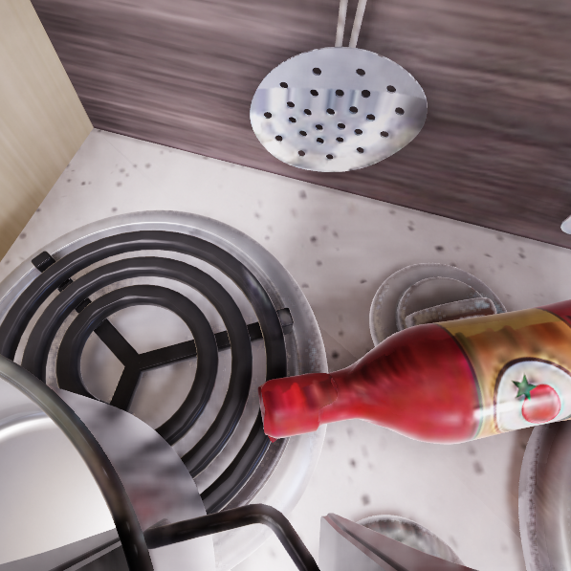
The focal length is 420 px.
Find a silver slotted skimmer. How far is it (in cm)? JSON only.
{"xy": [347, 159], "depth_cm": 15.7}
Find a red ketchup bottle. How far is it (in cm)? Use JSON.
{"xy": [400, 378], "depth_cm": 11.7}
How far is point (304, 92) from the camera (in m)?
0.138
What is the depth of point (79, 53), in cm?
16.9
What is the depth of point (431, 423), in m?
0.115
